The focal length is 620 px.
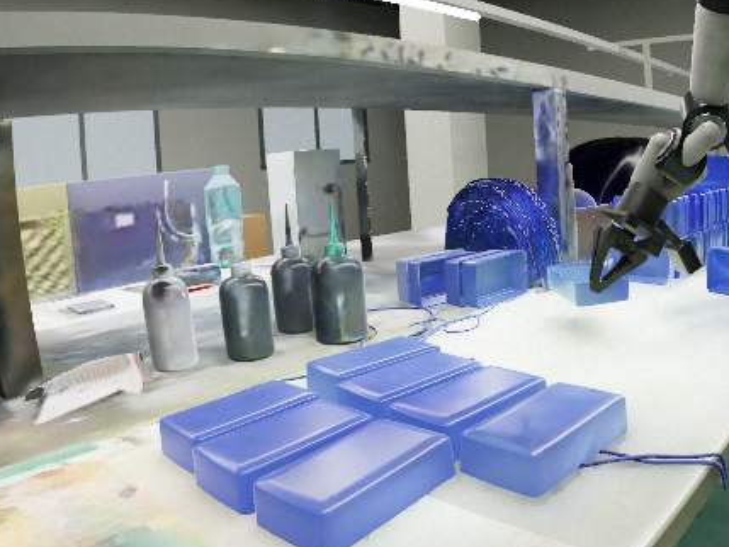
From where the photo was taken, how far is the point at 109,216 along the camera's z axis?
1538 mm

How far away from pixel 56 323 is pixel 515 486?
100.3 cm

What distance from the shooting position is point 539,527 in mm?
368

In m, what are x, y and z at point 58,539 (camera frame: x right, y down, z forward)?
(-0.226, 0.188, 0.388)

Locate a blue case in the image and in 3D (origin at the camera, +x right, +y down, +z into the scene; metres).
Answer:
(330, 484), at (-0.024, 0.136, 0.389)

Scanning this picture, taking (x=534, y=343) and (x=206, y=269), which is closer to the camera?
(x=534, y=343)

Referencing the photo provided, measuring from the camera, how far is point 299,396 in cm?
55.9

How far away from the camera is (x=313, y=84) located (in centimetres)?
105.1

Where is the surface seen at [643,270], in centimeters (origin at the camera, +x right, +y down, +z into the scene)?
(51.6, -0.5, 107.9)

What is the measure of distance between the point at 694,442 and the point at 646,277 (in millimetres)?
683

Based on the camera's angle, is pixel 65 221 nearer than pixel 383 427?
No

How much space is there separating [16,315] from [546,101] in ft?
3.172

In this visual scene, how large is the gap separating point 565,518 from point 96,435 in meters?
0.451

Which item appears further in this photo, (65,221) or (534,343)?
(65,221)

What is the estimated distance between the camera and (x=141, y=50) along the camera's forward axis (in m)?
0.591

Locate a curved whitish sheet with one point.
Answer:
[87,391]

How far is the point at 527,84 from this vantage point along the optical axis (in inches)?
41.36

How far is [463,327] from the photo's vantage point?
0.880 m

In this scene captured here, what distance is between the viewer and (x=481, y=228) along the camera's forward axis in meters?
1.143
